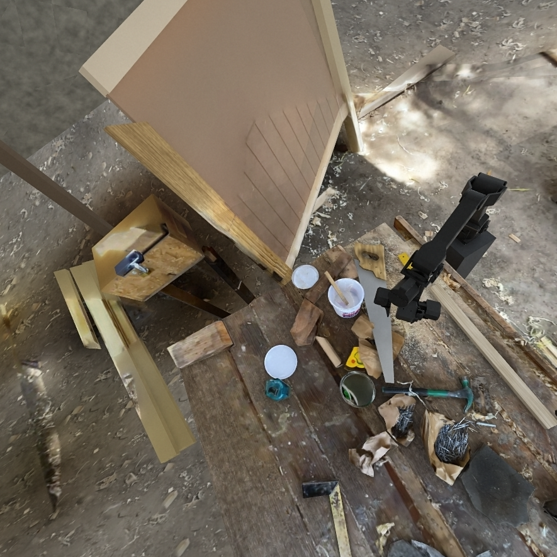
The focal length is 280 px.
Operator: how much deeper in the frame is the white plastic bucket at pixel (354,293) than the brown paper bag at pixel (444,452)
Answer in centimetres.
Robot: 25.4 cm
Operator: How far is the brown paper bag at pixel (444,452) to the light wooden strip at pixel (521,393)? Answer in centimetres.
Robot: 28.6 cm
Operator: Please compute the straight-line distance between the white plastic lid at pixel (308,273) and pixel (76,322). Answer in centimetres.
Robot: 153.2 cm
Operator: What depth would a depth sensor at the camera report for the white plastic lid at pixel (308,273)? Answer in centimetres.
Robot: 117.5 cm
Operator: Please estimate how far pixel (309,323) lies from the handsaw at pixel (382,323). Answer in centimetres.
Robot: 25.5 cm
